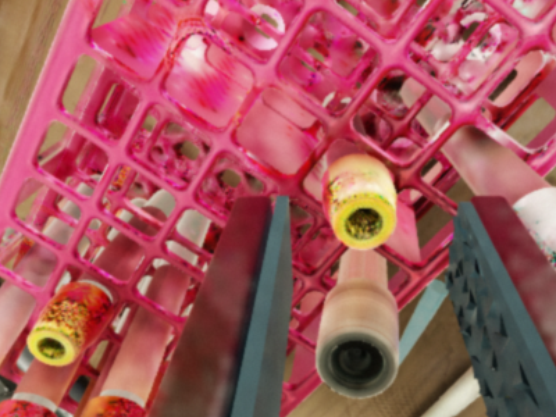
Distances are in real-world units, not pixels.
Question: How long would a straight line from the point at (x=39, y=371) to the point at (x=469, y=280) be?
Answer: Roughly 5 in.

Question: distance from camera to the point at (x=355, y=385)?
Answer: Roughly 4 in.

Question: I'd like to know the distance between the point at (x=203, y=407) and the point at (x=355, y=385).
Answer: Roughly 2 in.

Question: The point at (x=305, y=11) closer than the point at (x=203, y=407)? Reply YES or NO.
Answer: NO.

Question: Looking at this photo, what's the depth of the point at (x=384, y=291)?
Answer: Roughly 4 in.

